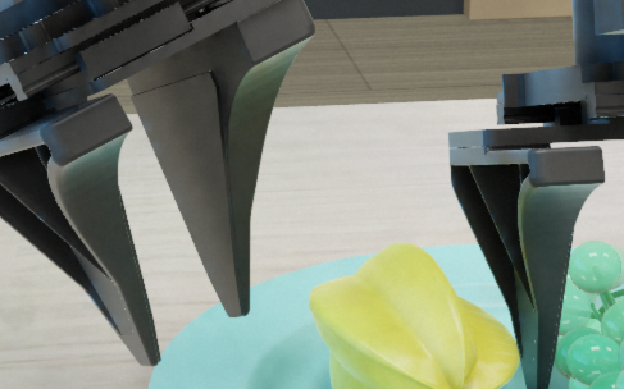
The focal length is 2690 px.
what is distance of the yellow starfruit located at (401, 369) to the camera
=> 30.8 inches
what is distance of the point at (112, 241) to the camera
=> 28.0 inches
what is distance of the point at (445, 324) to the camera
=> 31.0 inches
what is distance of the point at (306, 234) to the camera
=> 39.1 inches
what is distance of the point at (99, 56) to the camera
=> 26.0 inches
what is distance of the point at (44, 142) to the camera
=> 25.9 inches
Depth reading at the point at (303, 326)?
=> 35.0 inches
